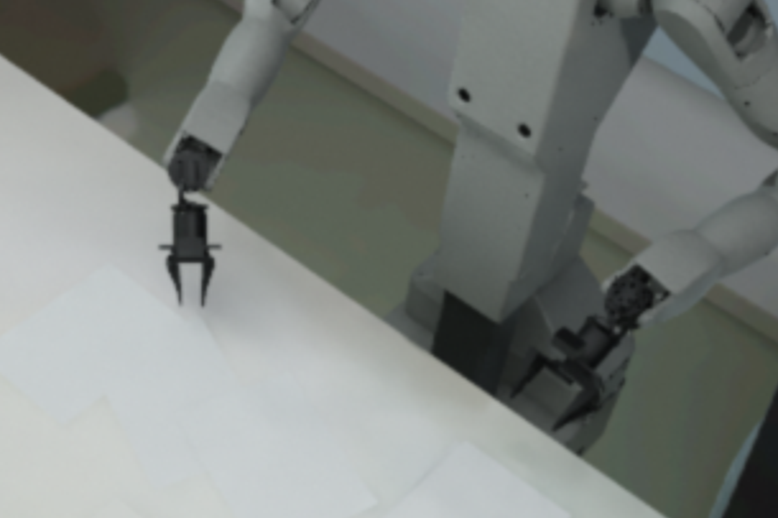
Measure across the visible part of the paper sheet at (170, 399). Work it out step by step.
Actual span ≈ 20.7 cm
Edges: (122, 424), (230, 370)
Apparent span = sqrt((230 - 122)^2 + (424 - 370)^2) = 121 px
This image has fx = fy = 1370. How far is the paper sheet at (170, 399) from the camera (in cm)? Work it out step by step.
Distance from the camera = focal length * actual span / apparent span = 1370 * 20.7 / 121 = 234.4 cm
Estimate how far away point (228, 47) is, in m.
2.308
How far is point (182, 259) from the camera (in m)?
2.226
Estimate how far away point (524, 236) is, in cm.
239.8
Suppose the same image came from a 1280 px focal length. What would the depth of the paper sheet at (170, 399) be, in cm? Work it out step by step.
Distance from the camera = focal length * actual span / apparent span = 1280 * 20.7 / 121 = 219.0 cm
